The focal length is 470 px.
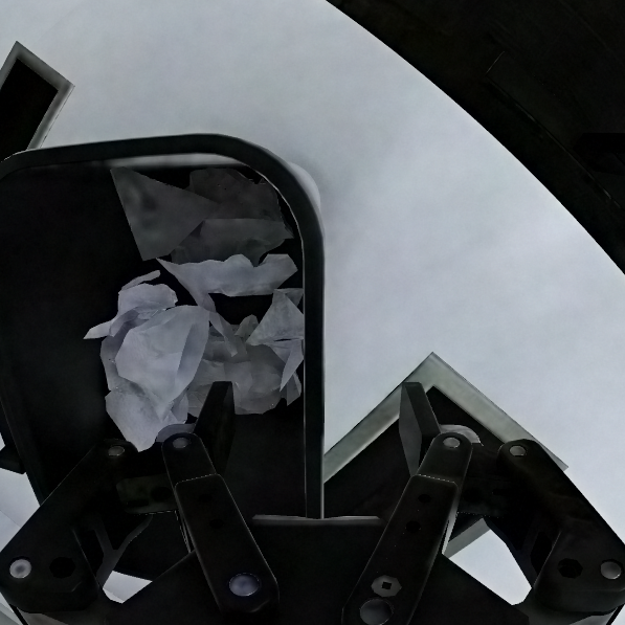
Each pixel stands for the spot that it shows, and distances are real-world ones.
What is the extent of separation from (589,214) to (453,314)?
1.005 meters

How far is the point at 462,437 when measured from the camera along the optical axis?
5.07 inches

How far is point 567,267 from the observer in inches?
11.14

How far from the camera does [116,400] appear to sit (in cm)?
23.3

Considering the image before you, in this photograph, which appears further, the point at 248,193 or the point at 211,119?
the point at 211,119

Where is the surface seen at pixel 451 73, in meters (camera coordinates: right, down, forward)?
(0.329, -0.556, 0.981)

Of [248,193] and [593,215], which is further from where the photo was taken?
[593,215]

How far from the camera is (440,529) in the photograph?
91mm

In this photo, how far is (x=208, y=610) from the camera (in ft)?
0.254

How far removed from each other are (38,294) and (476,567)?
421 millimetres

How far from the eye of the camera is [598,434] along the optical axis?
1.066 feet

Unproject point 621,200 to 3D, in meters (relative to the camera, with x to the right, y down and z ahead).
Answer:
(0.744, -0.257, 0.950)

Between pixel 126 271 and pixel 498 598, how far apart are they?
0.779ft

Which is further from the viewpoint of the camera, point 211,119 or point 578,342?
point 578,342

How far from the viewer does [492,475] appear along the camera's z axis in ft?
0.392

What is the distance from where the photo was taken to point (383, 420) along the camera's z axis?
333 millimetres

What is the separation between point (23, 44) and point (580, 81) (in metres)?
1.171

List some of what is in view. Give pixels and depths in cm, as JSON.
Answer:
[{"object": "crumpled white paper", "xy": [273, 267], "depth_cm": 22.4}]
